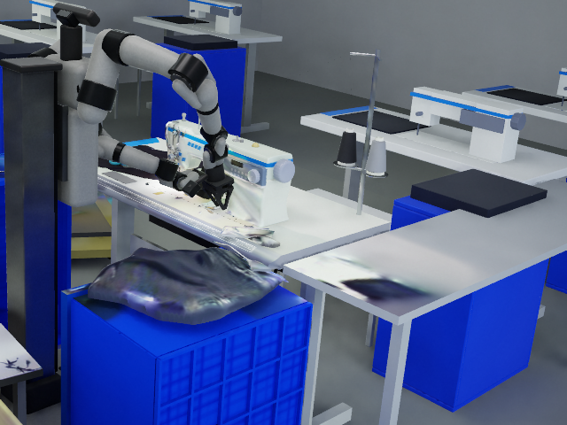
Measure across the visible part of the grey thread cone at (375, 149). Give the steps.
Physical size ≈ 12.1 cm
Edges: (375, 136), (375, 175)
Size in the image = 175 - 136 = 39 px
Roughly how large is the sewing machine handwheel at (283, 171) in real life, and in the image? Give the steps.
Physical size ≈ 7.2 cm
Edges: (280, 182), (287, 159)
Size in the image = √((287 - 280)² + (182 - 159)²) = 24 px
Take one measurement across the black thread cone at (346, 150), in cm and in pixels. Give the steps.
Physical size ≈ 12.0 cm
Edges: (346, 128), (346, 166)
Size in the image = 166 - 128 = 38 px
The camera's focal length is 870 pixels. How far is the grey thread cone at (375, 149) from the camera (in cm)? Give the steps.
Distance = focal length · physical size / size in the image = 870 · 12.1 / 39 = 269.9 cm
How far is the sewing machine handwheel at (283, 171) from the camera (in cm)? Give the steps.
Distance = focal length · physical size / size in the image = 870 · 7.2 / 24 = 261.0 cm
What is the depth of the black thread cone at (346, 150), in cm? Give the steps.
Distance = focal length · physical size / size in the image = 870 · 12.0 / 38 = 274.7 cm
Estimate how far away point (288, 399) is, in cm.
240.2
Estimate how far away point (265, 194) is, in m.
2.64
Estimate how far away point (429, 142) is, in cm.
387.6
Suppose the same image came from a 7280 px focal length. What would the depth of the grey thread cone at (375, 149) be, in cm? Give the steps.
Distance = focal length · physical size / size in the image = 7280 · 12.1 / 39 = 2258.7 cm
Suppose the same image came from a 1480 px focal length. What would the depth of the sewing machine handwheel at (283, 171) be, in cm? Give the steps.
Distance = focal length · physical size / size in the image = 1480 · 7.2 / 24 = 444.0 cm
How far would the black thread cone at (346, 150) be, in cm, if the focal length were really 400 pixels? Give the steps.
Distance = focal length · physical size / size in the image = 400 · 12.0 / 38 = 126.3 cm
